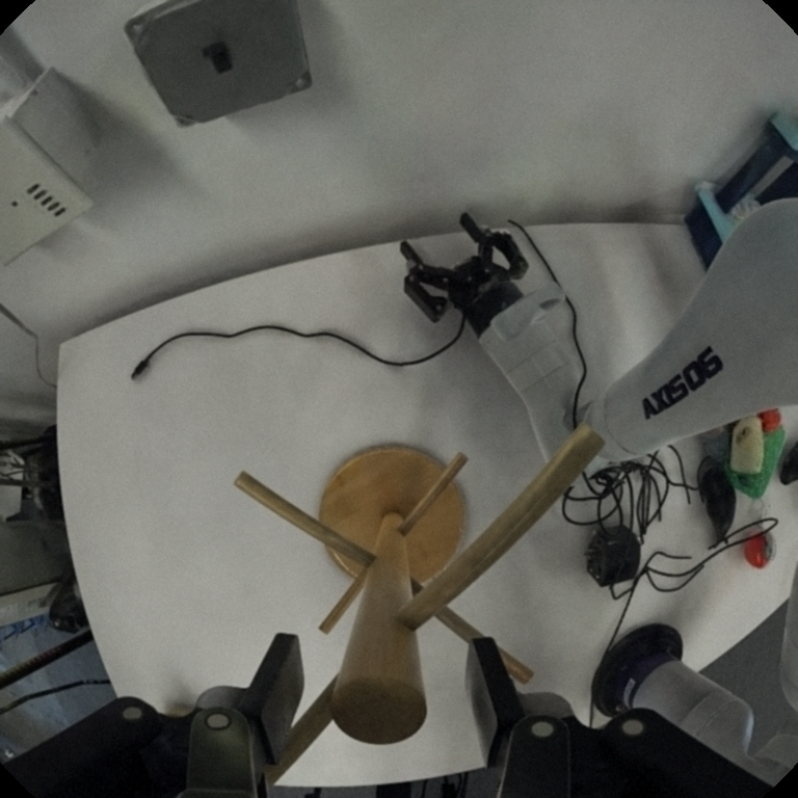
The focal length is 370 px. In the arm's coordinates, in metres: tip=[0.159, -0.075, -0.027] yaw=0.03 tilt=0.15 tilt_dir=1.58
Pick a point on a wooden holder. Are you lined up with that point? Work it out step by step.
Wooden holder: pixel (375, 528)
Where the gripper would land: (388, 647)
Offset right in the image ≈ -0.021 m
Offset up in the image ≈ -0.006 m (measured parallel to the ground, though from here the point appears above the landing spot)
Image right, in the arm's axes = (cos(yaw), sin(yaw)) = (cos(0.03), sin(0.03)) = (1.000, 0.030)
Image up, in the arm's axes = (-sin(yaw), cos(yaw)) = (-0.030, 1.000)
Move = offset right · image right + offset up · image up = -0.021 · (1.000, 0.030) + (-0.006) · (-0.030, 1.000) = (-0.021, -0.007) m
New position = tip + move = (0.159, -0.075) + (-0.021, -0.007) = (0.138, -0.082) m
Distance to move = √((-0.021)² + (-0.007)²) = 0.022 m
Lined up (within 0.02 m)? 0.022 ≥ 0.02, so no
